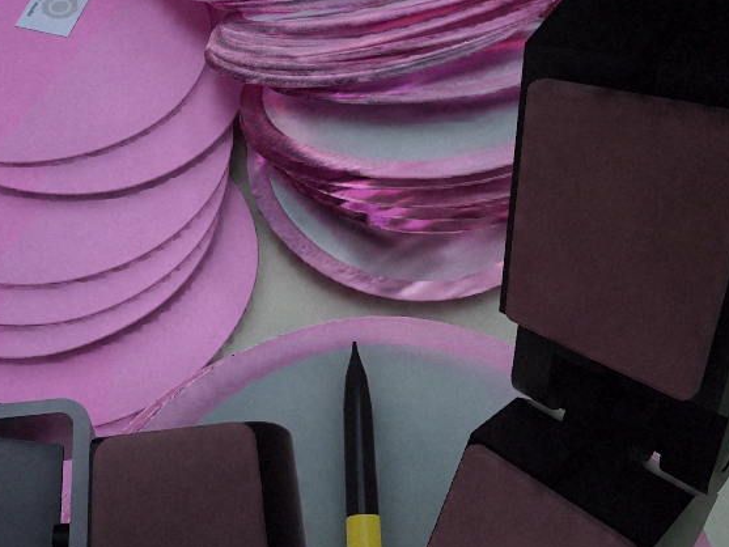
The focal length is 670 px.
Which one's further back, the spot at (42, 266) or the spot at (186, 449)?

the spot at (42, 266)

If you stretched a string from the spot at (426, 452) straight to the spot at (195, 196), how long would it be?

7.3 inches

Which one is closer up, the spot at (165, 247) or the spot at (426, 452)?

the spot at (426, 452)

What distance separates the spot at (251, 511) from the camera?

3.3 inches

